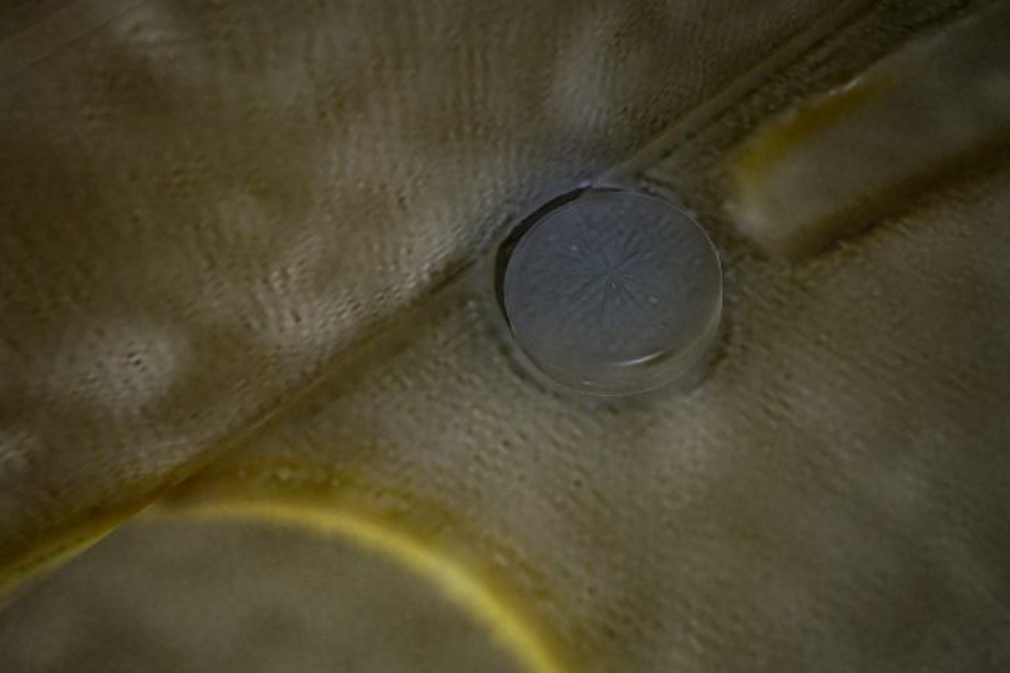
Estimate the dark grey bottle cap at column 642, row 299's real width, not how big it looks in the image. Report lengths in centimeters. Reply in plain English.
I'd estimate 3.0 cm.

